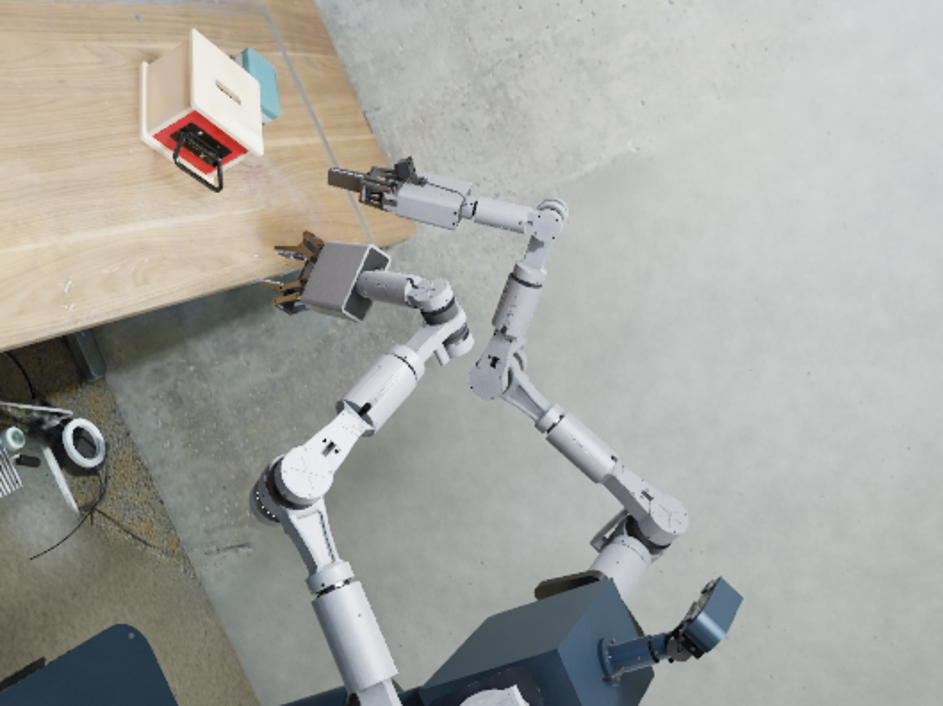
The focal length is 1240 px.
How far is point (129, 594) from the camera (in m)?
2.700
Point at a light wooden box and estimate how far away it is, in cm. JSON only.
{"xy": [188, 72], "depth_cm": 179.9}
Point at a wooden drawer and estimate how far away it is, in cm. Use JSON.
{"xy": [205, 141], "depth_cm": 182.9}
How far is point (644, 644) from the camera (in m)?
1.655
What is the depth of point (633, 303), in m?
2.393
